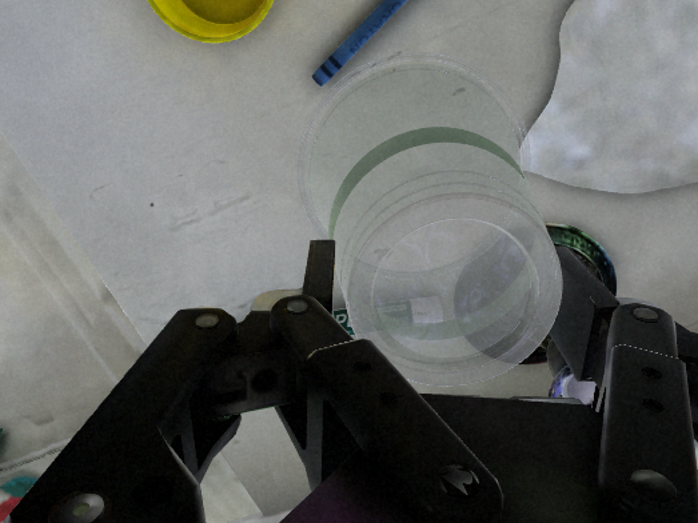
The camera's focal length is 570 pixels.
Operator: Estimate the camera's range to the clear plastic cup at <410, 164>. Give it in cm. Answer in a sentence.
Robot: The camera is 14.4 centimetres from the clear plastic cup at <410, 164>.
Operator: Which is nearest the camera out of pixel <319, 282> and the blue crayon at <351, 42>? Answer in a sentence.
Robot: Pixel <319, 282> is closest.
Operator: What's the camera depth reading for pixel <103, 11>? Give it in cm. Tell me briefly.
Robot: 26.6 centimetres or so.
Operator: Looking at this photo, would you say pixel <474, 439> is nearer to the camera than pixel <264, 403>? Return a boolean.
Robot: True
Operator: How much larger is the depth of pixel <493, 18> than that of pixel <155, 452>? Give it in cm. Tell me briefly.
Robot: Just about 18.7 centimetres.
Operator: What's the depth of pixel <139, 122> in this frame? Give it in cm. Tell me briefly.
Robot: 29.0 centimetres or so.
